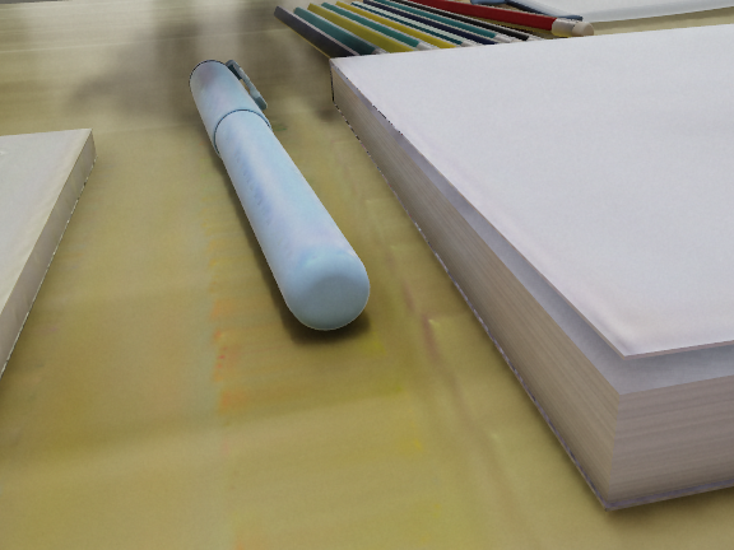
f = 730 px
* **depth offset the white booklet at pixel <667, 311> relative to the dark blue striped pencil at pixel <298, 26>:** -270 mm
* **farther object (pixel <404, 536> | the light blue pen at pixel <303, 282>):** the light blue pen at pixel <303, 282>
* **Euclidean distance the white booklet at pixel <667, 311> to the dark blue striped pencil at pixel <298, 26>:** 301 mm
